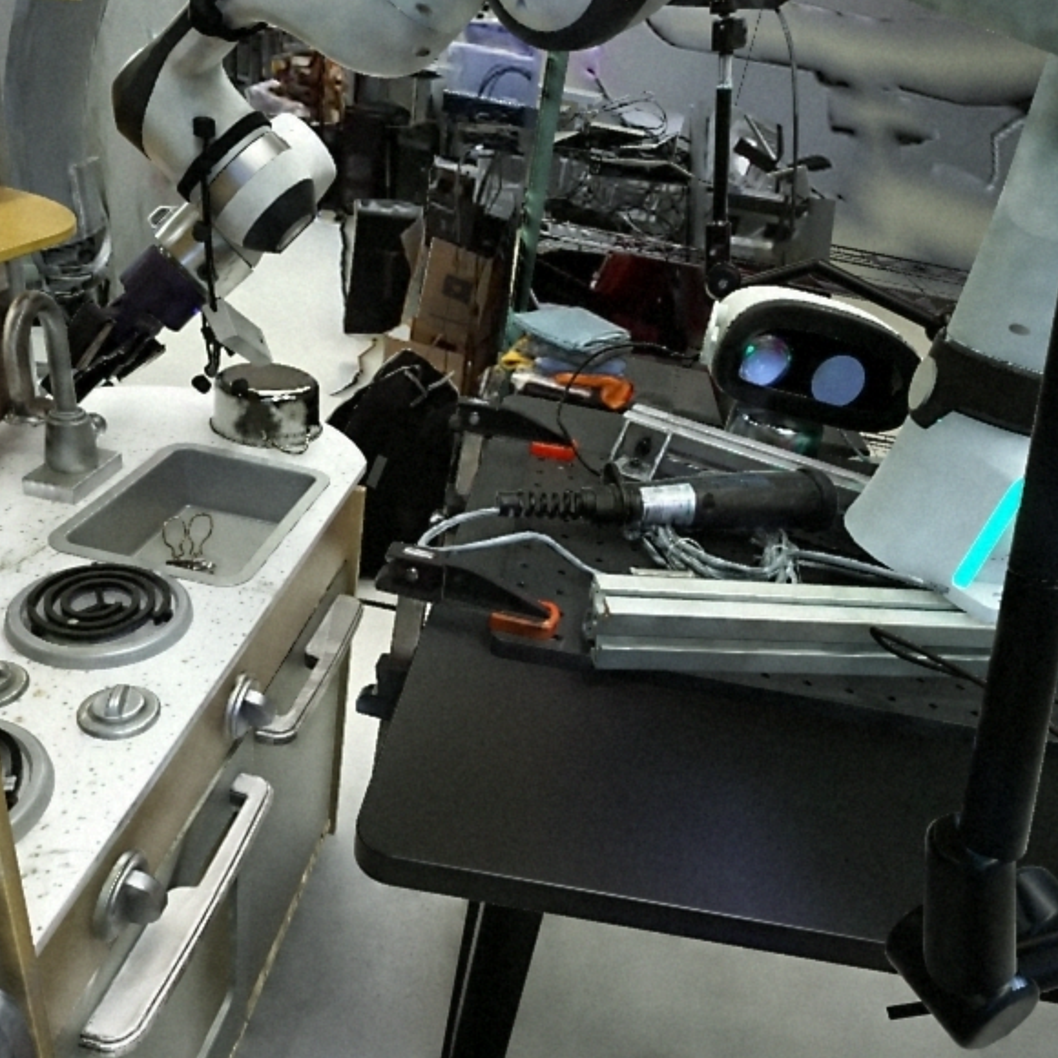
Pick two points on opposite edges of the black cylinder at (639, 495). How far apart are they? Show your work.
Real size ≈ 25.0 cm
Opposite edges: (496, 492), (839, 501)
Apparent size = √((839 − 496)² + (501 − 492)²) = 343 px
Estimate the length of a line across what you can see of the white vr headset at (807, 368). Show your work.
Real size ≈ 10.2 cm
Opposite edges: (795, 417), (826, 299)
Apparent size = √((826 − 795)² + (417 − 299)²) = 122 px
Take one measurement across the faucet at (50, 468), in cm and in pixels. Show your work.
Real size ≈ 8.8 cm
Opposite edges: (23, 492), (96, 430)
Apparent size = √((96 − 23)² + (492 − 430)²) = 96 px
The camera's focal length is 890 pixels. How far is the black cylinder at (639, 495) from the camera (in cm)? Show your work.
Distance = focal length × real size / apparent size = 890 × 25.0 / 343 = 64.9 cm
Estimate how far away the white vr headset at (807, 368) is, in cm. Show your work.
Distance = focal length × real size / apparent size = 890 × 10.2 / 122 = 74.4 cm
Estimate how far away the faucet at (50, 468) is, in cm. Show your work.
Distance = focal length × real size / apparent size = 890 × 8.8 / 96 = 81.6 cm
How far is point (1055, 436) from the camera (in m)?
0.19
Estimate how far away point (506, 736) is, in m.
0.46
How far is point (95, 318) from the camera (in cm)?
81.8
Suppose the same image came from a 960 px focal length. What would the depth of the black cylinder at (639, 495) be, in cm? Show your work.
Distance = focal length × real size / apparent size = 960 × 25.0 / 343 = 70.0 cm
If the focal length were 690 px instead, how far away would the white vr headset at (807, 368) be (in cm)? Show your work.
Distance = focal length × real size / apparent size = 690 × 10.2 / 122 = 57.7 cm
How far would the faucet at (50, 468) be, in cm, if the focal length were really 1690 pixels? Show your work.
Distance = focal length × real size / apparent size = 1690 × 8.8 / 96 = 154.9 cm
